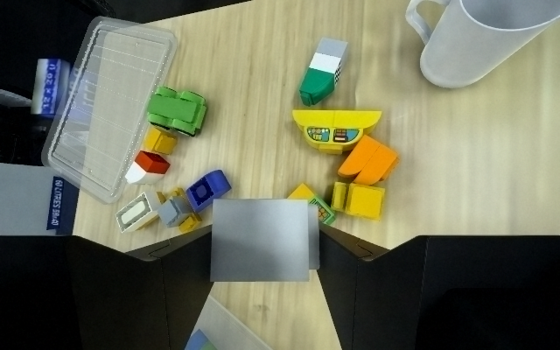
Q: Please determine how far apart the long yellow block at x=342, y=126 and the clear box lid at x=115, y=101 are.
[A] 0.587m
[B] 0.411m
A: B
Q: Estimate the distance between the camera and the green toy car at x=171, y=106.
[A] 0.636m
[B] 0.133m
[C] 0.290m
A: C
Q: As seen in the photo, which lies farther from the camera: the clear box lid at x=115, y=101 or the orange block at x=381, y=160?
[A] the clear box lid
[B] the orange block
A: A
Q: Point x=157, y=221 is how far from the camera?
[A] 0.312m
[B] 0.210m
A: A
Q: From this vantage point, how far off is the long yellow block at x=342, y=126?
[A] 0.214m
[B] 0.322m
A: A
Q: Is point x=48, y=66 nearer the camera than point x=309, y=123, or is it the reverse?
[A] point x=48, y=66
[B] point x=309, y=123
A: B
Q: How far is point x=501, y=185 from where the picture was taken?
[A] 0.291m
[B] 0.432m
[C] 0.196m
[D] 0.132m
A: C
